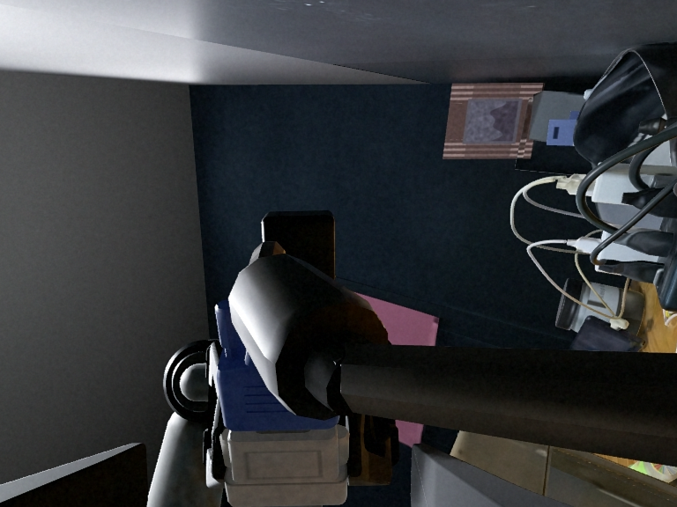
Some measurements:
please estimate depth for the white charger at (x=583, y=246)
(in m) Tell me briefly. -> Approximately 0.38 m.
At what distance from the camera does the spot at pixel (x=73, y=113) appear in m? Tell me briefly. -> Depth: 1.54 m.
Quick one: depth of the spot at pixel (x=18, y=313) in m? Tell me briefly. -> Close to 1.51 m.
Estimate how far from the lens the spot at pixel (x=570, y=139) is. (in m) Tell me briefly. -> Close to 0.70 m.
